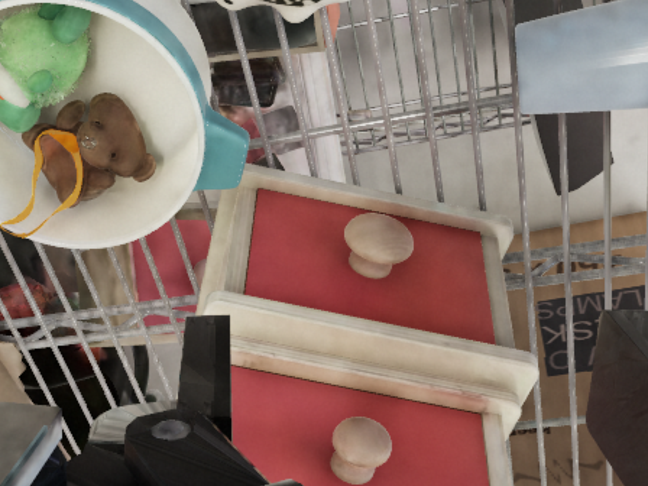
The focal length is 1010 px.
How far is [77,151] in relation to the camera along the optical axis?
0.480m

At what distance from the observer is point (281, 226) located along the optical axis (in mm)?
499

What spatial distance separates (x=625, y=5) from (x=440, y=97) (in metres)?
0.727

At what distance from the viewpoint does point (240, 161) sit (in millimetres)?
454

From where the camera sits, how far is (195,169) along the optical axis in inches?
17.81

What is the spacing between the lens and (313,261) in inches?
19.01

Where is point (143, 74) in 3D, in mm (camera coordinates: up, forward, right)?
(80, 490, -87)

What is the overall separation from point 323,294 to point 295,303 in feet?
0.052

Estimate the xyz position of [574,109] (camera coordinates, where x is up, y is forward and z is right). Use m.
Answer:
(0.056, 0.460, 0.106)

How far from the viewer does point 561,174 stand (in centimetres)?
52.5

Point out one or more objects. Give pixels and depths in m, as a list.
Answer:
- green toy (39,41): 0.455 m
- wooden box (384,304): 0.470 m
- brown toy (122,145): 0.485 m

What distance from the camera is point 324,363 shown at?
44.2 centimetres

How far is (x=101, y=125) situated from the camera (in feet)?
1.588
